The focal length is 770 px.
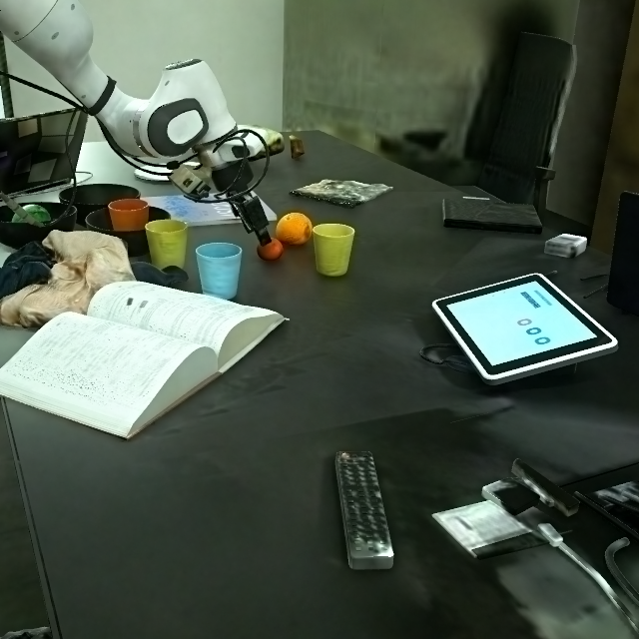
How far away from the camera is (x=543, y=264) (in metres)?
1.532

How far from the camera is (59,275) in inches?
48.10

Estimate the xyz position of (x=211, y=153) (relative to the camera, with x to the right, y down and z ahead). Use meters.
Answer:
(-0.188, -0.288, 1.327)

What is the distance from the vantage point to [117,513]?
79.5cm

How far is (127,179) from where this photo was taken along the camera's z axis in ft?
6.595

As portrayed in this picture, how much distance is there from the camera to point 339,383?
1.060 metres

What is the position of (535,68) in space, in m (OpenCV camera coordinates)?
(0.796, -0.925, 2.824)

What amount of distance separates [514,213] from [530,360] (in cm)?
81.4

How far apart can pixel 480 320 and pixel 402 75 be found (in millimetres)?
2002

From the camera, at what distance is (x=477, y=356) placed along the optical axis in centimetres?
108.0

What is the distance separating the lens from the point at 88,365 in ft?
3.303

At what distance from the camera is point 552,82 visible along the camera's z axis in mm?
2706

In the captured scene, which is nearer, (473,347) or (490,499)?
(490,499)

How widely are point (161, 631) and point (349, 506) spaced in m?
0.226

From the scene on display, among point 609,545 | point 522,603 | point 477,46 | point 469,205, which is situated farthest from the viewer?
point 477,46

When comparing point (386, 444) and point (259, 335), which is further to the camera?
point (259, 335)

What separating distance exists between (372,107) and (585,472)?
7.743 feet
